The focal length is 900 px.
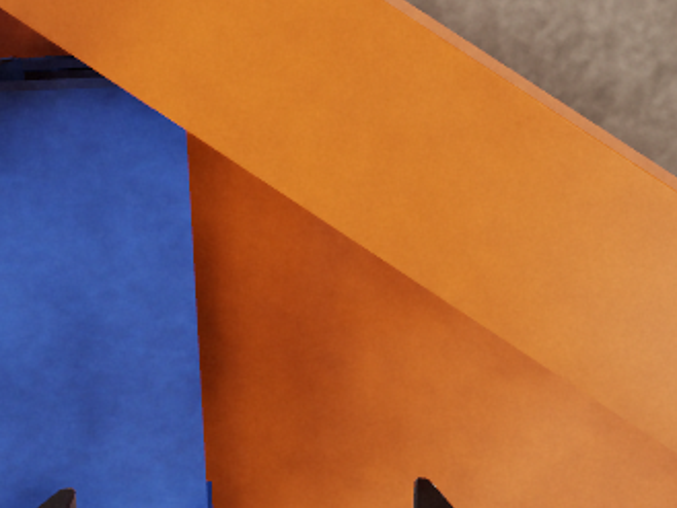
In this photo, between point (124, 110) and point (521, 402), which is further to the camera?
point (521, 402)

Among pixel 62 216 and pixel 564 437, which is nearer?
pixel 62 216

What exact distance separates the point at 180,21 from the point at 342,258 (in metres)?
0.075

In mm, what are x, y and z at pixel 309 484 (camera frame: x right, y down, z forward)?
(-6, 44, 174)

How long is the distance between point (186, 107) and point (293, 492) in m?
0.105

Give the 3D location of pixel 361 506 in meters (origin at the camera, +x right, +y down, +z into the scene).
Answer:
(0.004, 0.048, 0.174)

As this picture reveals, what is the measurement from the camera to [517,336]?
9.3 centimetres

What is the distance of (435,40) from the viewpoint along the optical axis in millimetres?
84

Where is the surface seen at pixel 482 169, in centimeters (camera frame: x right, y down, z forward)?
(1.4, -0.8, 8.7)

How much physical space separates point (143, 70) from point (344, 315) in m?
0.079

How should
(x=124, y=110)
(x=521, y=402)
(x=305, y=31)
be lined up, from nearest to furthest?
1. (x=305, y=31)
2. (x=124, y=110)
3. (x=521, y=402)

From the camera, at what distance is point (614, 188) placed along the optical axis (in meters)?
0.086

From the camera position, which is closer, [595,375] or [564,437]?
[595,375]

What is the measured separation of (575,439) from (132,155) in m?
0.090

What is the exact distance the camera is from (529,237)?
0.089 metres

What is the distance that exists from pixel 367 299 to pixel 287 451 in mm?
36

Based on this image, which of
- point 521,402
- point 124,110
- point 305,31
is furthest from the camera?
point 521,402

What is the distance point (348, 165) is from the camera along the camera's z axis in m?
0.090

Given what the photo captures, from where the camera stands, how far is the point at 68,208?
129 mm

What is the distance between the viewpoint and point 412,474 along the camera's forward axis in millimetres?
169

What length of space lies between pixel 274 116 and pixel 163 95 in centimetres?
1.2

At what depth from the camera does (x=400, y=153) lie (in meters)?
0.088

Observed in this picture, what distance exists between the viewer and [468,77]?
0.277 feet
